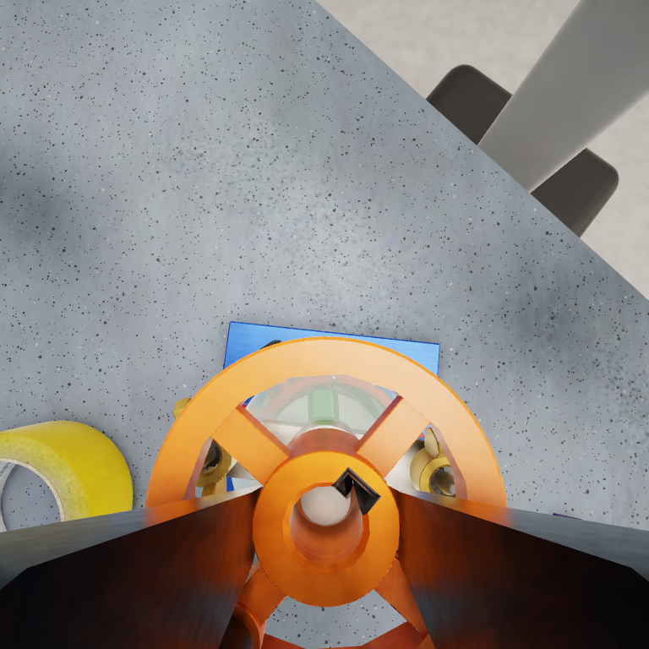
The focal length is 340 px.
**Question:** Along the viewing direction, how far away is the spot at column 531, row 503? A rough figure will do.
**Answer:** It's roughly 24 cm from the lens.

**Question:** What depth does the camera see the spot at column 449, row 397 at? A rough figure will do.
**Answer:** Roughly 9 cm.

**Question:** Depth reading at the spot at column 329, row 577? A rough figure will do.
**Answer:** The spot at column 329, row 577 sits about 8 cm away.

